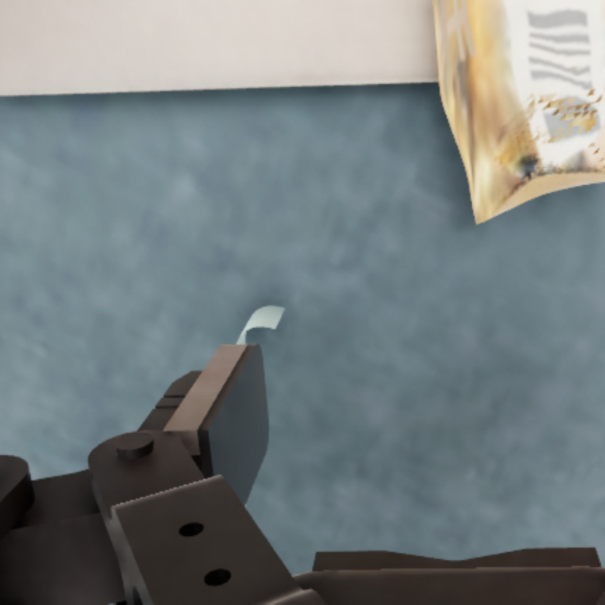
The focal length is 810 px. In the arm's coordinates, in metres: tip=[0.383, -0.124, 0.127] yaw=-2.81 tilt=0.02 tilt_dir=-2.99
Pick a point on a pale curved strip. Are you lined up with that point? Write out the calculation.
Pale curved strip: pixel (266, 320)
Where the gripper would land: (433, 247)
Offset right in the picture: about -0.050 m
Offset up in the picture: about -0.018 m
Picture right, in the arm's axes = (cos(yaw), sin(yaw)) = (cos(-2.81), sin(-2.81)) = (-0.946, -0.326)
Picture up, in the arm's axes = (-sin(yaw), cos(yaw)) = (0.326, -0.946)
Move = offset right * picture right + offset up * picture up = -0.050 * (-0.946, -0.326) + (-0.018) * (0.326, -0.946) = (0.041, 0.033) m
New position = tip + move = (0.383, -0.124) + (0.041, 0.033) = (0.424, -0.091) m
Length of the move = sqrt(0.041^2 + 0.033^2) = 0.053 m
Lined up (within 0.02 m)? 0.053 >= 0.02, so no
